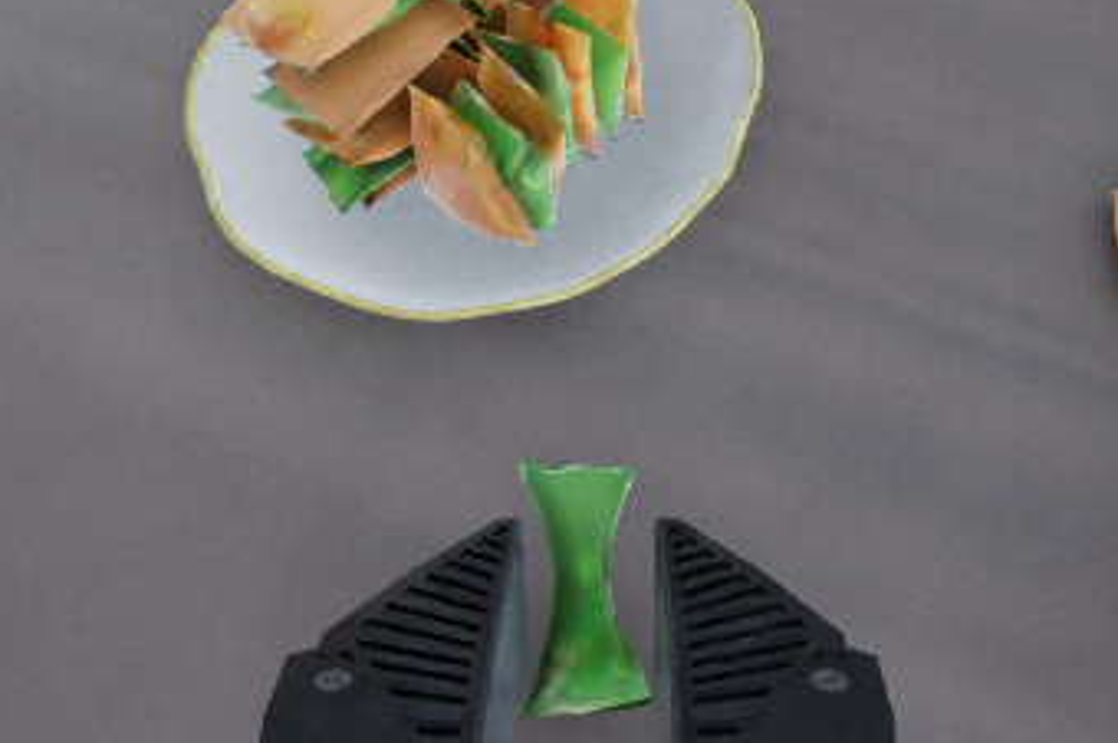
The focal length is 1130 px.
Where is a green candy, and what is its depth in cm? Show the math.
Location: (606, 669)
Endpoints: (582, 467), (585, 713)
Apparent size = sqrt((585 - 582)^2 + (713 - 467)^2) = 246 px
True size: about 4.4 cm
Depth = focal length * true size / apparent size = 1130 * 4.4 / 246 = 20.2 cm
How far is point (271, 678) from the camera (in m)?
0.26
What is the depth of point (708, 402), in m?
0.29
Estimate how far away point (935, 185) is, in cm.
31.2
